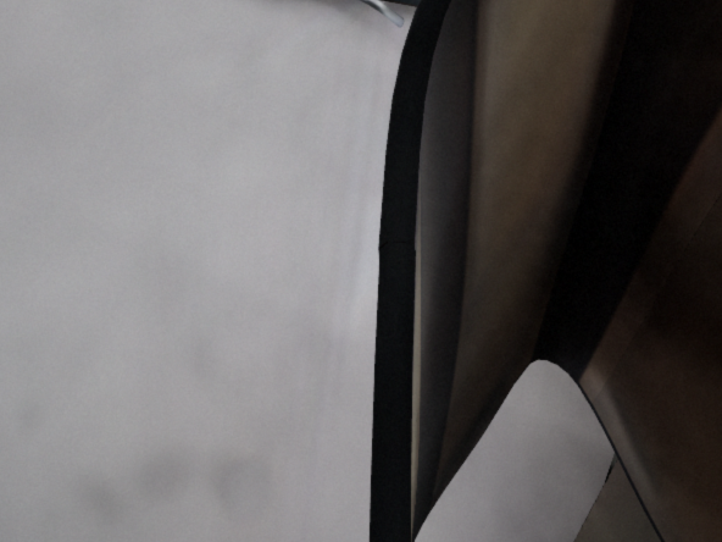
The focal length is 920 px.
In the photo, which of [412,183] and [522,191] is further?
[522,191]

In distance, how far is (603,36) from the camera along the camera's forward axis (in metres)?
0.159

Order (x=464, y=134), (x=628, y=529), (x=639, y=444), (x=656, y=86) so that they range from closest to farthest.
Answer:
(x=464, y=134)
(x=656, y=86)
(x=639, y=444)
(x=628, y=529)

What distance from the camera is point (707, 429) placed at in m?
0.228

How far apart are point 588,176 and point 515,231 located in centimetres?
5.2

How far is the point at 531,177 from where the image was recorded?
15.8 centimetres

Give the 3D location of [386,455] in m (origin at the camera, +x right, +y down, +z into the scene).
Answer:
(0.002, 0.014, 0.068)

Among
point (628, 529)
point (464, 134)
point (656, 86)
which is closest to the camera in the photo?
point (464, 134)

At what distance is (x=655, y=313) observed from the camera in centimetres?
23.1

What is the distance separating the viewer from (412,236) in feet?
0.252

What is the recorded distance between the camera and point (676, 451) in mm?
252

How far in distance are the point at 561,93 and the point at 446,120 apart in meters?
0.052

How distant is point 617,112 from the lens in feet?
0.633

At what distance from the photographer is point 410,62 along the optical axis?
8.5cm

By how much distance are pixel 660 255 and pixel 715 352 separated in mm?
25

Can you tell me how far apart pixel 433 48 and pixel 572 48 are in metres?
0.064

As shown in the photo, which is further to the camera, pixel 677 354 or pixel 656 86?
pixel 677 354

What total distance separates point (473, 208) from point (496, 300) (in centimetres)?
5.4

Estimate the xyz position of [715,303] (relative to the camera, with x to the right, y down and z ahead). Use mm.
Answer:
(77, 7, 200)

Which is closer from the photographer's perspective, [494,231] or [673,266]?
[494,231]

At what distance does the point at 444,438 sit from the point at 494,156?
107mm

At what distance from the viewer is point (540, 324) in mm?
283

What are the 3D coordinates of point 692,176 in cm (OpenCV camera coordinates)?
(6.8, -1.9, 18.8)
